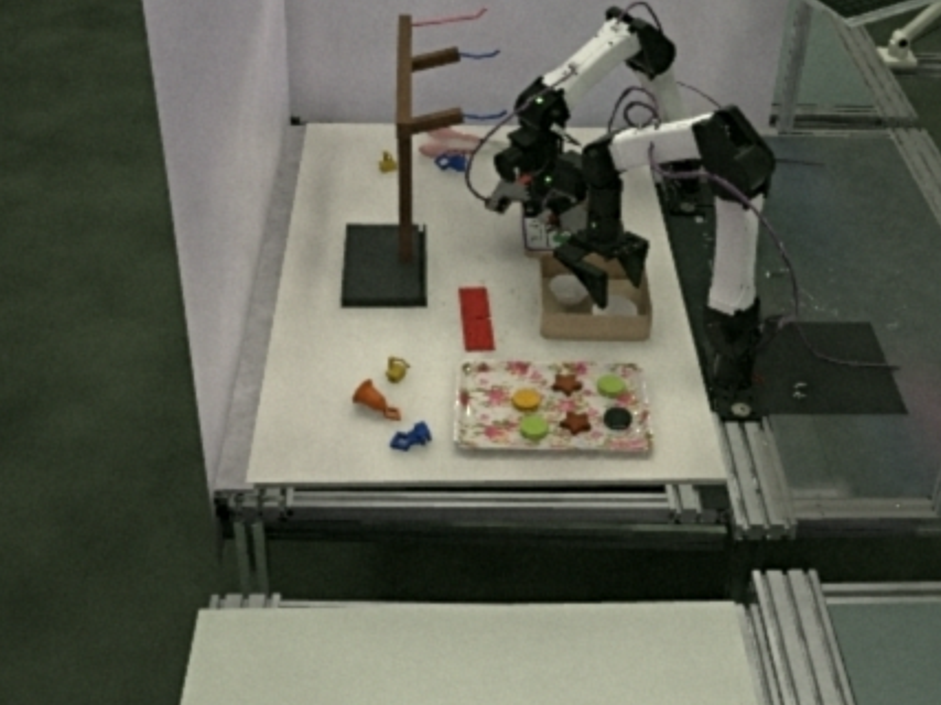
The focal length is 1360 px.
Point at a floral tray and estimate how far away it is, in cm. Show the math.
Location: (496, 421)
Endpoints: (454, 403), (649, 407)
Apparent span = sqrt((649 - 454)^2 + (407 - 403)^2) = 195 px
Real span: about 30.4 cm
Distance = focal length * real span / apparent span = 1360 * 30.4 / 195 = 212.0 cm
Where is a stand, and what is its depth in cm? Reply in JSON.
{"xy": [399, 267], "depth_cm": 238.7}
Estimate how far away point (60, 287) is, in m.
3.613
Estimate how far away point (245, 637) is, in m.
1.723
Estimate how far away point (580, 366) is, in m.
2.201
